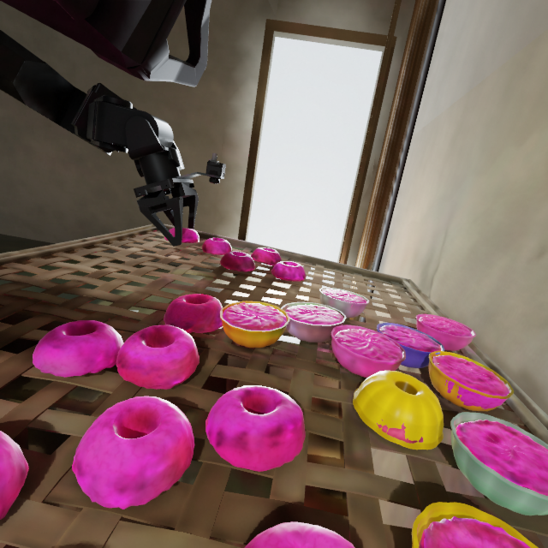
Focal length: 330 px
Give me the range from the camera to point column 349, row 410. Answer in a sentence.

I'd estimate 244 millimeters.

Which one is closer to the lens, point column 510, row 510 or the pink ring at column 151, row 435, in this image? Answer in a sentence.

I'd say the pink ring at column 151, row 435.

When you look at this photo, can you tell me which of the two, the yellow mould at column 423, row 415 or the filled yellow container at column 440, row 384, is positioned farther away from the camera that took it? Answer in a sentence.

My answer is the filled yellow container.

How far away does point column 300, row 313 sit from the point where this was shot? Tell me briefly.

333 millimeters or so.

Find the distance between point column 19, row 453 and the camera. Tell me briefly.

Approximately 155 millimeters.

